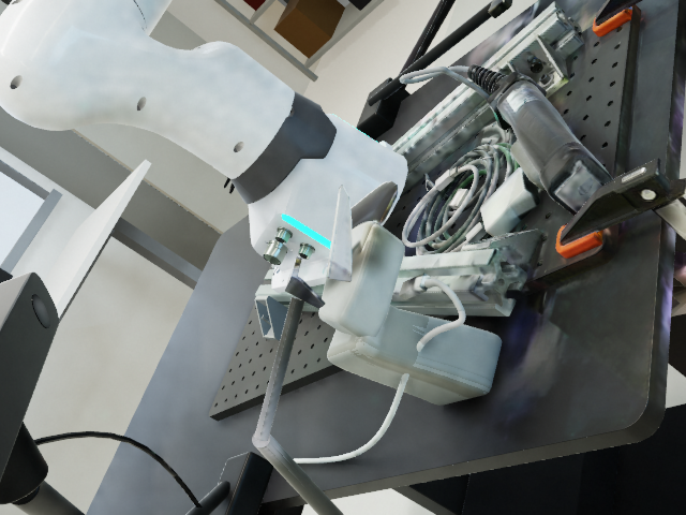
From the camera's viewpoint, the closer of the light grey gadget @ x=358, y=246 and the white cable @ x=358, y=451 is the light grey gadget.
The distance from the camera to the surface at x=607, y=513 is 48.6 inches.
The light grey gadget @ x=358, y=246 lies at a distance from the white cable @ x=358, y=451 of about 7.8 inches.
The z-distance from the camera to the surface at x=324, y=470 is 29.3 inches.
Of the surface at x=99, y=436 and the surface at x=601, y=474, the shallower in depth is the surface at x=99, y=436.
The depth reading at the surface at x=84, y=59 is 26.8 inches.
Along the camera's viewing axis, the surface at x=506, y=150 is 30.0 inches out.
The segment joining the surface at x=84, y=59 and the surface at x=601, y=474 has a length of 38.6 inches.
